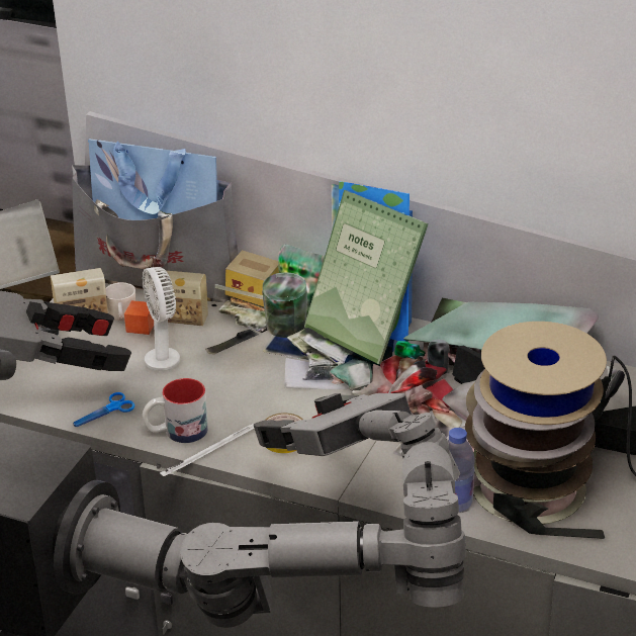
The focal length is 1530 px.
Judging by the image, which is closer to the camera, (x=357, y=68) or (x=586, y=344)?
(x=586, y=344)

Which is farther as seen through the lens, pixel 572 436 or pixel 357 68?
pixel 357 68

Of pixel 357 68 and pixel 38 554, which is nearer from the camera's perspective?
pixel 38 554

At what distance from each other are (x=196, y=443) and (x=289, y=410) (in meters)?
0.200

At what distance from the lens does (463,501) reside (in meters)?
2.693

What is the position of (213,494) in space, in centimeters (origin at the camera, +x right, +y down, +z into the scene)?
(-19.5, 33.1, 285.6)

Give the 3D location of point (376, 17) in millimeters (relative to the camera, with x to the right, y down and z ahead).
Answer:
(113, -578, 2939)

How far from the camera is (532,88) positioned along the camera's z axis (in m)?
2.896

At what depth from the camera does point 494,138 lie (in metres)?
2.983

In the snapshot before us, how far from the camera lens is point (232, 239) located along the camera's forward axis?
3242 millimetres

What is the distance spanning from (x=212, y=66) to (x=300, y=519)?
966 mm

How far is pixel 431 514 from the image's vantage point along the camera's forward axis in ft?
6.658

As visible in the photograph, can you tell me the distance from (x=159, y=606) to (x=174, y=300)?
626mm

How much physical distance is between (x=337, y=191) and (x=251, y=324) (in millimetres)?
336

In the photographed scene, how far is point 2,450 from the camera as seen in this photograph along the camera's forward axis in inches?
88.53

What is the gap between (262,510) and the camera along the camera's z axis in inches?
111.47

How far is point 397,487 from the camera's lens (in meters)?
2.770
